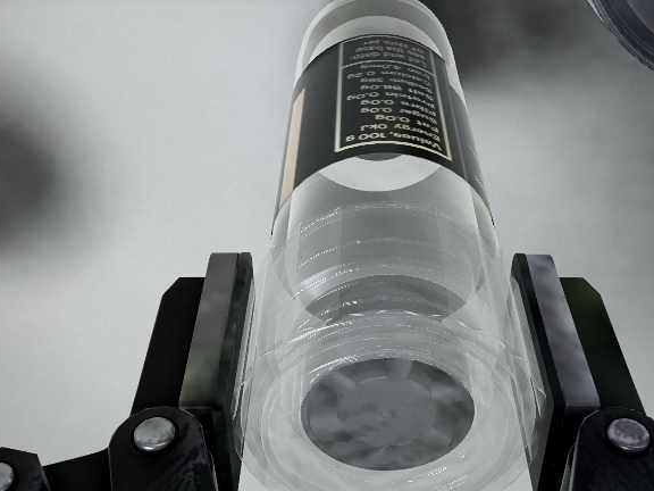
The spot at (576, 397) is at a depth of 11.0 centimeters.
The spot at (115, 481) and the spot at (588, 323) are 7.5 centimeters apart.
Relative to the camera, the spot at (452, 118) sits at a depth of 16.4 centimeters.
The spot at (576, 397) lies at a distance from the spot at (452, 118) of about 7.1 centimeters.
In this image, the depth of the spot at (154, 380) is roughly 11.9 centimeters.
